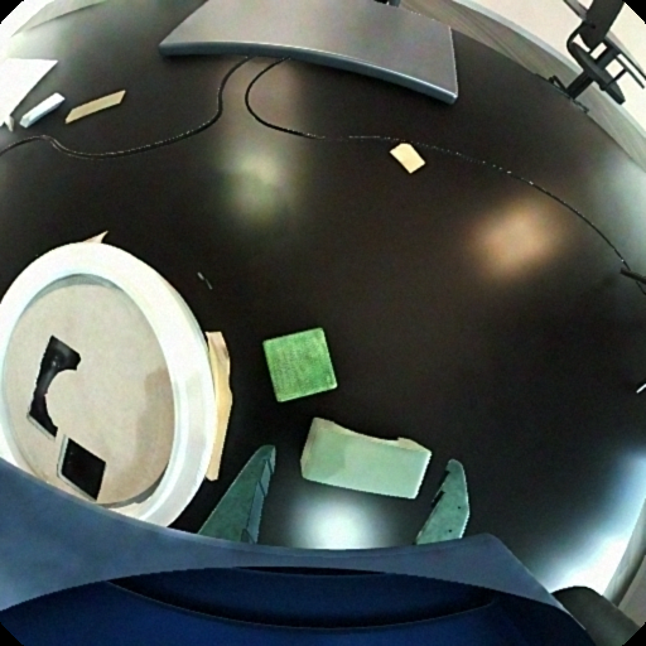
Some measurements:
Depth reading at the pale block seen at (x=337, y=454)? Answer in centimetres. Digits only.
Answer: 13.5
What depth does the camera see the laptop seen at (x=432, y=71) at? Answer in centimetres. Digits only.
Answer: 19.6
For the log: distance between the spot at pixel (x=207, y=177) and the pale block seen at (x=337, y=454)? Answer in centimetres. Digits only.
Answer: 18.5
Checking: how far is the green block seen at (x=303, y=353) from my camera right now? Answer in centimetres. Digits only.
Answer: 13.9
